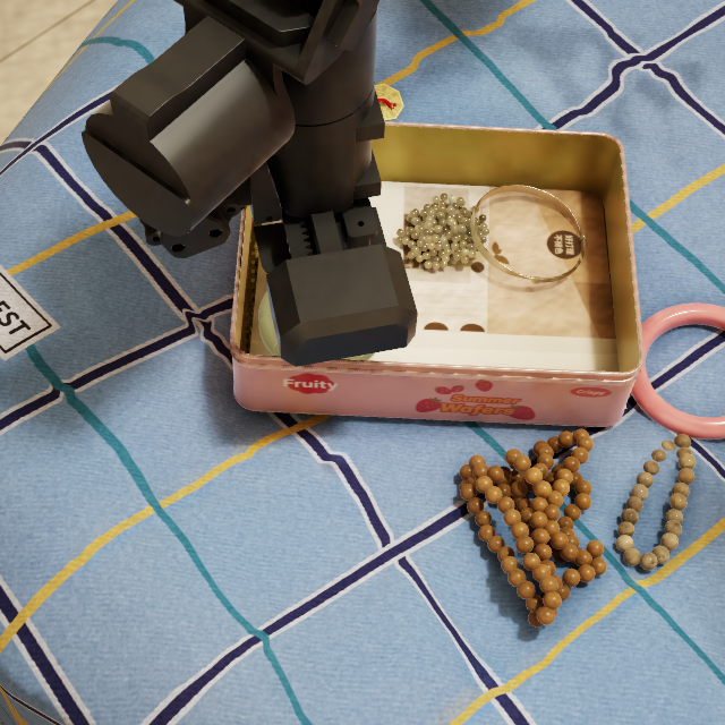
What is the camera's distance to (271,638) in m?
0.626

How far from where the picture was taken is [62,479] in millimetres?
661

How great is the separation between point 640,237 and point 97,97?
31.8 centimetres

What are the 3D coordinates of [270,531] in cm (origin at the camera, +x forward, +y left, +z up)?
(65.8, 4.4, -8.0)

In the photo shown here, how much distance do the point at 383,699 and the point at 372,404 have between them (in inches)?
5.86

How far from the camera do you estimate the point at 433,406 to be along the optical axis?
0.691 meters

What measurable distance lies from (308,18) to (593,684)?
0.315 meters

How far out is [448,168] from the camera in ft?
2.529

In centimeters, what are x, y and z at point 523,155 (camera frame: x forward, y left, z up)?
(76.1, -8.8, 11.3)

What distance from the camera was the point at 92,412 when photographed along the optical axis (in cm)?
68.3

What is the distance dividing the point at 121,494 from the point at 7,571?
0.064m

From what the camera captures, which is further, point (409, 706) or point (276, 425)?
point (276, 425)

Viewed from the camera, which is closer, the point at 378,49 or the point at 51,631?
the point at 51,631

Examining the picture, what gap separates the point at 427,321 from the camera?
73.0 centimetres

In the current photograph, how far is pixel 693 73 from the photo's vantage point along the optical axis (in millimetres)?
824

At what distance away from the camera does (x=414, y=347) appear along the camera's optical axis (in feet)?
2.366

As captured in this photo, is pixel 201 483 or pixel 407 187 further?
pixel 407 187
